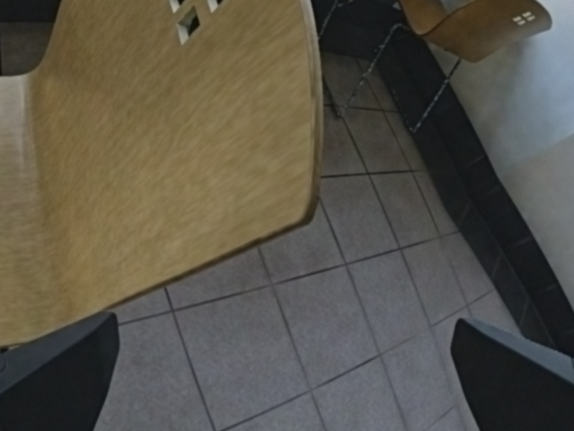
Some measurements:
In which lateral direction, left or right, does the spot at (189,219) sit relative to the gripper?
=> Left.
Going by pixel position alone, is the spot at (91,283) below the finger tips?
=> No.
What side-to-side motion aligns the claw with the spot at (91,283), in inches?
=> Left by 6.6 inches.
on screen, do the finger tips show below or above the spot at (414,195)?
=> Below.
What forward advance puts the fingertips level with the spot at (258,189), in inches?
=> Approx. 6.2 inches.
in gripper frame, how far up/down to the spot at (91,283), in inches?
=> Down by 4.3 inches.
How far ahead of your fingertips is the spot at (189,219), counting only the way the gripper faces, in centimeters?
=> Approx. 19.4 centimeters.
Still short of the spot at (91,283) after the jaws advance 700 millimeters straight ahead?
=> No.
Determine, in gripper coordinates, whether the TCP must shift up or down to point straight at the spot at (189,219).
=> Down.
